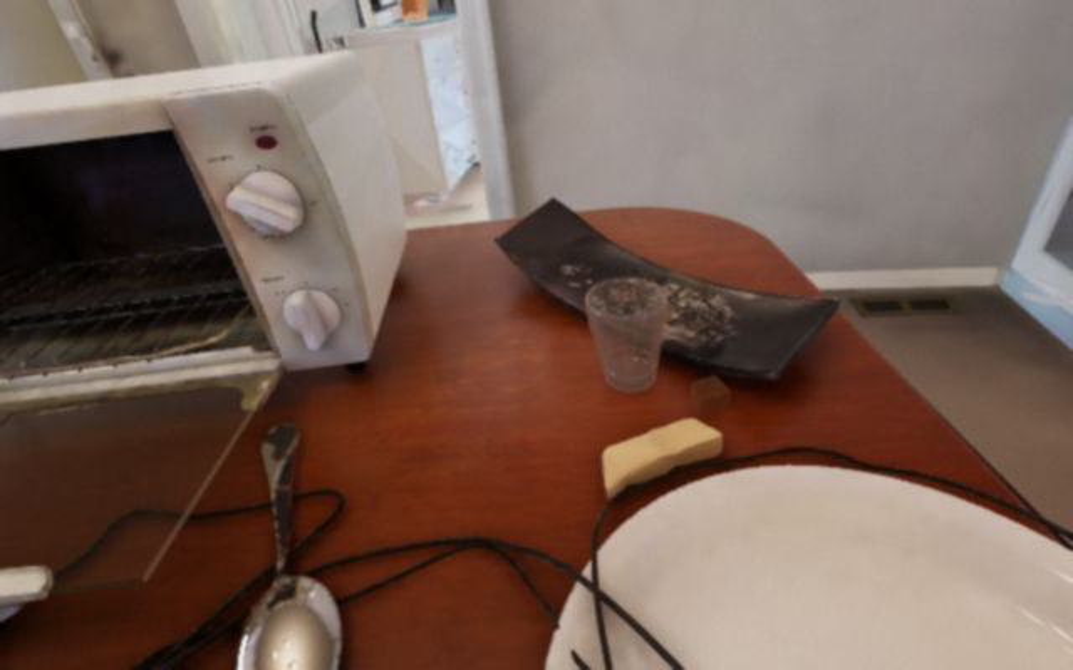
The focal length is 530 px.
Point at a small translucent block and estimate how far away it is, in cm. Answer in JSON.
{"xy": [703, 396], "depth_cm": 31.7}
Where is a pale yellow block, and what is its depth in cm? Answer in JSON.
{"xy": [629, 454], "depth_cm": 28.2}
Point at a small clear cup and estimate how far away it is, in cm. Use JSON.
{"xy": [617, 329], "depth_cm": 31.4}
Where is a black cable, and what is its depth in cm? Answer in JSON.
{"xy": [327, 565], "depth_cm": 25.9}
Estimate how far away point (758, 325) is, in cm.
36.3
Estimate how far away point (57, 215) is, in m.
0.512
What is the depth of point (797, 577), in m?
0.227
